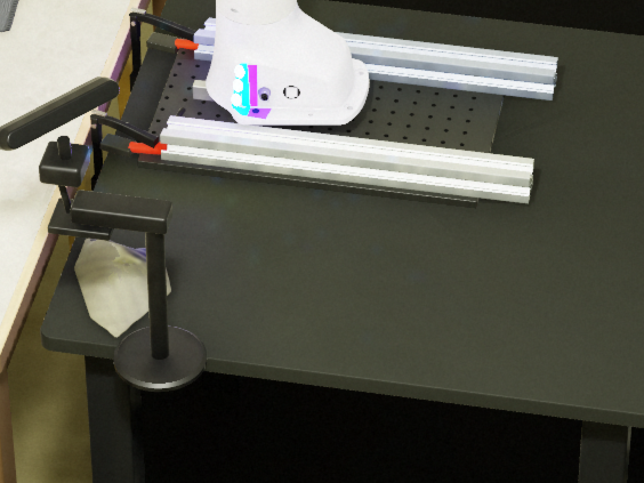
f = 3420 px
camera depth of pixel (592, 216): 4.60 m
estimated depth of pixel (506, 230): 4.58 m
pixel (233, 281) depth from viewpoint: 4.50 m
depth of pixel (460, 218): 4.60 m
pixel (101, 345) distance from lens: 4.41 m
